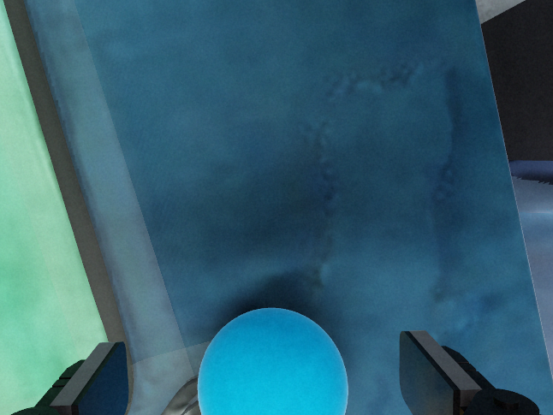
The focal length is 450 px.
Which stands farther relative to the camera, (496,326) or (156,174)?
(496,326)

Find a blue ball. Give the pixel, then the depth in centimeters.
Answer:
[277, 351], 16.6 centimeters

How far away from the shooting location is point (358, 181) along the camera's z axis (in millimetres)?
213

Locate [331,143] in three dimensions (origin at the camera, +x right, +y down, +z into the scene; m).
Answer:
(0.026, -0.030, 0.209)

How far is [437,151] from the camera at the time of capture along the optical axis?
21.5 cm

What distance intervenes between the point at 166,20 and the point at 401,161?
0.412 feet

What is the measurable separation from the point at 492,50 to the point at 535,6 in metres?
0.071

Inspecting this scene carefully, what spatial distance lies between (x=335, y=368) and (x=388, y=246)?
0.069 meters

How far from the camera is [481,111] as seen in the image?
214 mm

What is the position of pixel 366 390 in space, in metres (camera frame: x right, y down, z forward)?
(0.045, 0.091, 0.225)

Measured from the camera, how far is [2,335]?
0.201 meters

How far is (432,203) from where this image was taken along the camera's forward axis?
21.7 centimetres

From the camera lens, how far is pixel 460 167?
217 mm

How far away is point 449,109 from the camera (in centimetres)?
21.3

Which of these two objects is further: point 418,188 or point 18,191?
point 418,188

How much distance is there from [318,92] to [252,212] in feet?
0.209

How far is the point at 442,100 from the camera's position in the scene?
21.2 centimetres

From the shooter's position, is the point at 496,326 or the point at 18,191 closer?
the point at 18,191
